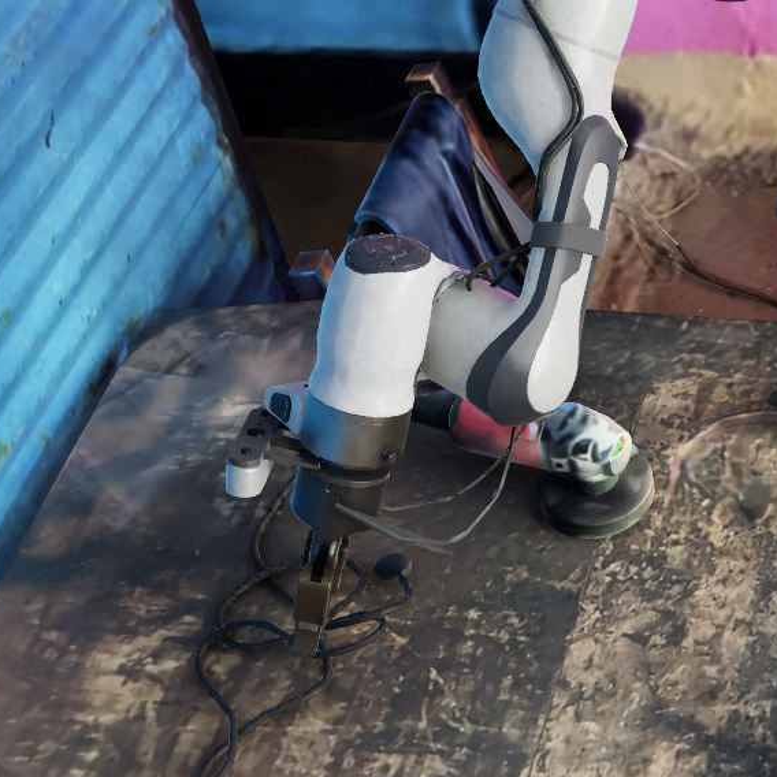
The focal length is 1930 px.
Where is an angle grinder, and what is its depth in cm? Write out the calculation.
Location: (587, 482)
Edges: (539, 500), (631, 443)
Size in the image = √((631 - 539)² + (500 - 443)²) = 108 px
Physical size ≈ 10.7 cm
Distance = focal length × physical size / size in the image = 1930 × 10.7 / 108 = 191.2 cm
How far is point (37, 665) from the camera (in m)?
1.83
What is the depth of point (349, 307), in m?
1.52
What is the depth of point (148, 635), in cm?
184.0
